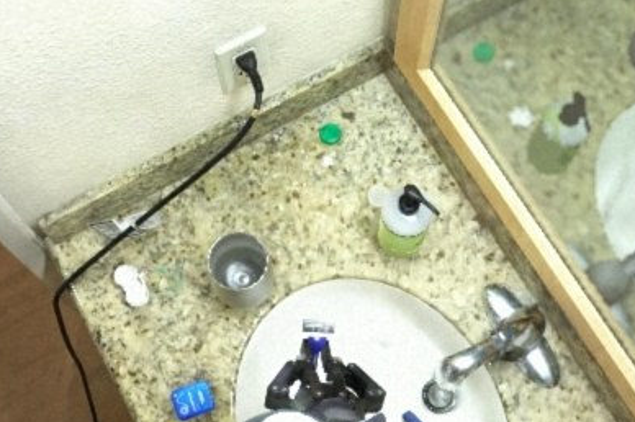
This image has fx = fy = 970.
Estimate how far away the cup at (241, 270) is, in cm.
130.2
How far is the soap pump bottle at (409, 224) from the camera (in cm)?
126.7
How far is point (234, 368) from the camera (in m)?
1.31
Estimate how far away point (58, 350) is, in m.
2.16
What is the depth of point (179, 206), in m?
1.39
